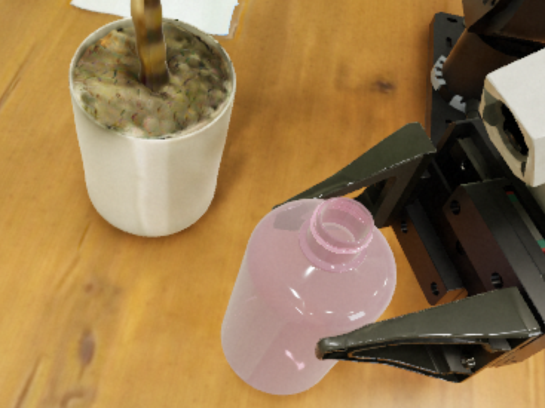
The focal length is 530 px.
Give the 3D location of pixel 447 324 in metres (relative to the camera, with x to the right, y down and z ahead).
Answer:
(0.065, 0.046, 0.213)

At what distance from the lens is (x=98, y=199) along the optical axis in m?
0.354

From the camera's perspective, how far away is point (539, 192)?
0.234 m

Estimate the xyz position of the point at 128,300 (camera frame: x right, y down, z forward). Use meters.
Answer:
(-0.097, 0.065, 0.344)

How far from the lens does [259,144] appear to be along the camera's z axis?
447 mm

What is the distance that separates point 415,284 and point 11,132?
12.95 inches

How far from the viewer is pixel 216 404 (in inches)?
12.55

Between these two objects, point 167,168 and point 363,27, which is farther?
point 363,27

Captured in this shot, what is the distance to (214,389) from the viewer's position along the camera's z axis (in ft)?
1.062

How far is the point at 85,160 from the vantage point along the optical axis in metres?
0.335

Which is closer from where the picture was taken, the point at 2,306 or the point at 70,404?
the point at 70,404

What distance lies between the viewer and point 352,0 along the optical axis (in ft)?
1.920

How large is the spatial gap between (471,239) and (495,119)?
0.057 meters

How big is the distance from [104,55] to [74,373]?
0.200 m

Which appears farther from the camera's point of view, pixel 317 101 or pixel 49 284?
pixel 317 101

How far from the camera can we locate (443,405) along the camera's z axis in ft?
1.159

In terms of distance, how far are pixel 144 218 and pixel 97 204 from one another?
0.133 feet
